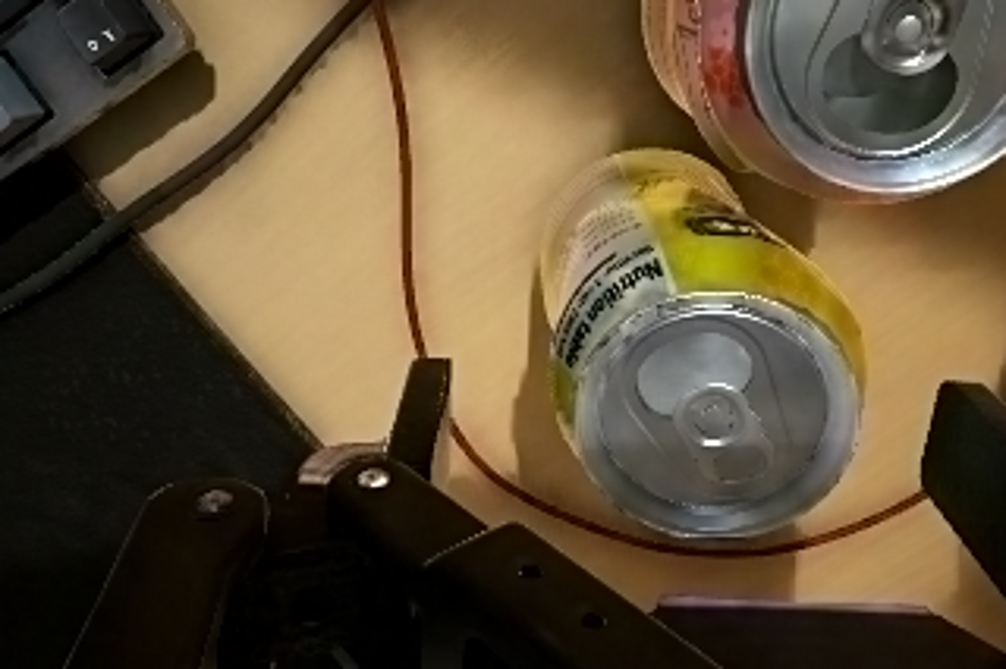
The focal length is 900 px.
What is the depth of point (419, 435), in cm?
12.9
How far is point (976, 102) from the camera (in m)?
0.151
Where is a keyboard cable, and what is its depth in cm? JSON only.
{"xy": [45, 281], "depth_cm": 27.7}
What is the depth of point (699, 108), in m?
0.227
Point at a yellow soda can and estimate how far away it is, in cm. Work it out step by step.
Pixel: (727, 353)
Edges: (578, 458), (792, 245)
Size in pixels = √((792 - 578)² + (458 - 245)²) = 302 px
Real size ≈ 5.9 cm
Distance from the camera = focal length · real size / size in pixels = 900 · 5.9 / 302 = 17.6 cm
